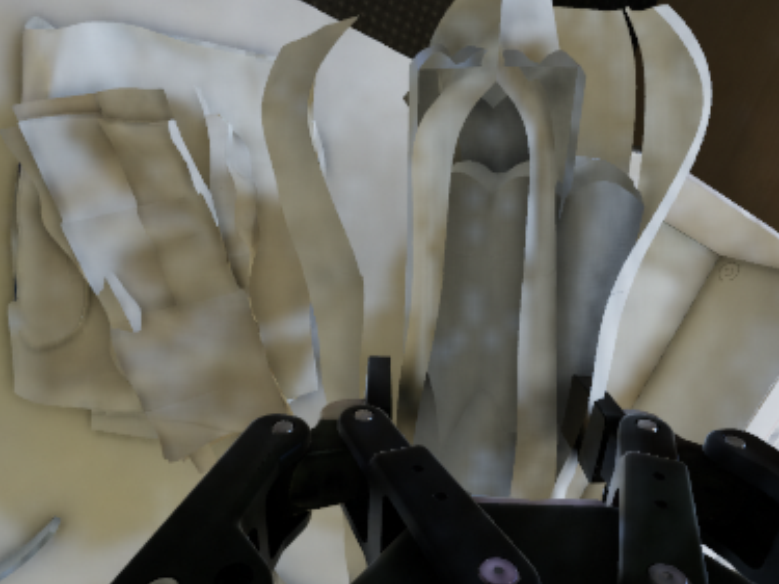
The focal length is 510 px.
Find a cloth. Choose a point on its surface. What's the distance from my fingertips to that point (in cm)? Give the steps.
Where the fingertips would meet: at (474, 382), depth ≈ 17.5 cm
Cloth: at (482, 167), depth ≈ 16.3 cm
Forward = object depth − fingertip depth = 16.3 − 17.5 = -1.2 cm
Right of the fingertips ≈ 0.2 cm
Down from the fingertips ≈ -6.9 cm
Distance = √(forward² + right² + down²) = √((-1.2)² + 0.2² + (-6.9)²) = 7.0 cm
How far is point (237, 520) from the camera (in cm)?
8.9
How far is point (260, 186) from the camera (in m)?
0.421
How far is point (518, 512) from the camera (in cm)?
9.7
